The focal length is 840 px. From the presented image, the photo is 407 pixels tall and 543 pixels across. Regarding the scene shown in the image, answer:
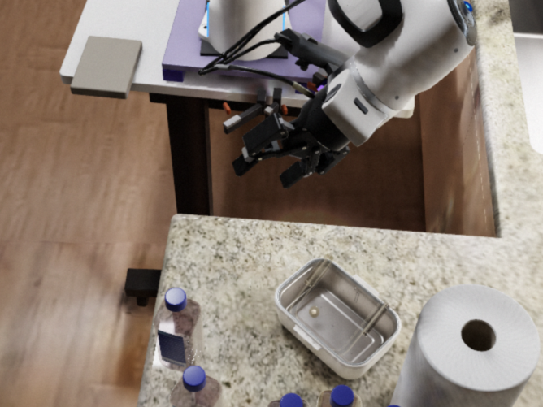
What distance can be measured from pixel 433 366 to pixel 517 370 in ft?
0.322

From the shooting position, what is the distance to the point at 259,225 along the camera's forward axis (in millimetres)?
1454

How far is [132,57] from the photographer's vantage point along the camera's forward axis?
1651mm

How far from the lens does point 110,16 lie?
1.757 m

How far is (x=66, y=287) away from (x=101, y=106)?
0.729 metres

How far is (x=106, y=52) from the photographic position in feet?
5.437

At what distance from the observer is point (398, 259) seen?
1.418 metres

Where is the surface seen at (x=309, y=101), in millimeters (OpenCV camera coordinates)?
(47, -126, 1042)

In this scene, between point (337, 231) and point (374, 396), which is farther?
point (337, 231)

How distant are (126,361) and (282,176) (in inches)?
50.43

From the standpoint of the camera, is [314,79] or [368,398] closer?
[368,398]

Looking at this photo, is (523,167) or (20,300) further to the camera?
(20,300)

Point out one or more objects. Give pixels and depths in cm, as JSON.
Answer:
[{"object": "grey box", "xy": [98, 77], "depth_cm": 161.3}, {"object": "white paper towel roll", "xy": [487, 367], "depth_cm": 99.4}]

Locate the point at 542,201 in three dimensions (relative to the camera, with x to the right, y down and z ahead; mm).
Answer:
(484, -3, 1503)

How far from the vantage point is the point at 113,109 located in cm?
285.0

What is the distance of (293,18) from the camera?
1.701 meters

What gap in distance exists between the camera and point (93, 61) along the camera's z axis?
1641 millimetres

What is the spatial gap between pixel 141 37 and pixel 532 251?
0.875 m
